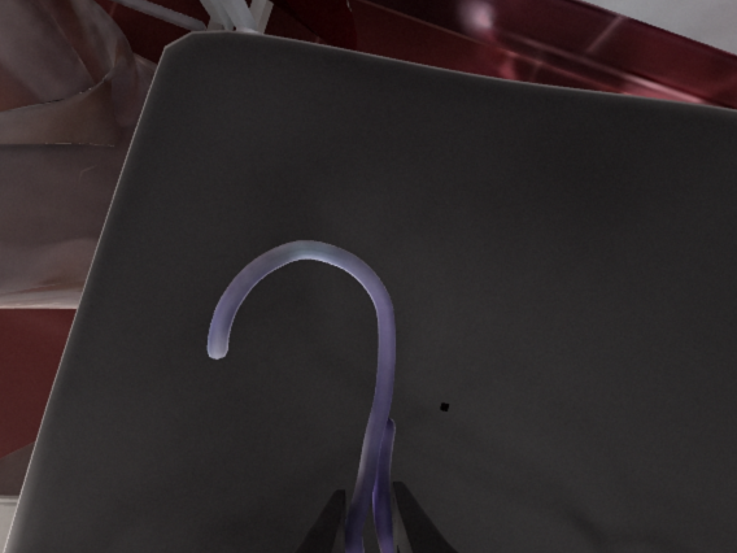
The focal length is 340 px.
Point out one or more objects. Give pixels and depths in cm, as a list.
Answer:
- purple hanger [367, 477]: 9.6 cm

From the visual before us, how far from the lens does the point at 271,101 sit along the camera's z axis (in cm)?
17.8

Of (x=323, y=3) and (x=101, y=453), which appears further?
(x=323, y=3)

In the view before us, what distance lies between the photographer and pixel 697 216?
0.564 ft

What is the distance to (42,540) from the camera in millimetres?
184

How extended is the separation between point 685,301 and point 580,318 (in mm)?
53

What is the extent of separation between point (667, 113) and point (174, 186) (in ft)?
0.87

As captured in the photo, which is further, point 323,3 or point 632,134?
point 323,3

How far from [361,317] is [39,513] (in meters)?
0.20

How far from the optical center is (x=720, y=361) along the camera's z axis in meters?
0.17

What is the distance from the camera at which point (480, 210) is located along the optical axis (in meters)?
0.17

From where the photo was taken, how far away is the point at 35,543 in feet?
0.61

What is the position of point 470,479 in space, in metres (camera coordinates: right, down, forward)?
(0.052, 0.103, 0.175)

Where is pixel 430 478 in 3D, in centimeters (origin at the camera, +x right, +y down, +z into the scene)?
(3.1, 10.2, 17.5)

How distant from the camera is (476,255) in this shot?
17.4cm

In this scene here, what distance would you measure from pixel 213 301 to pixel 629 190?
0.22 meters

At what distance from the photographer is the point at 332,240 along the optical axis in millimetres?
176
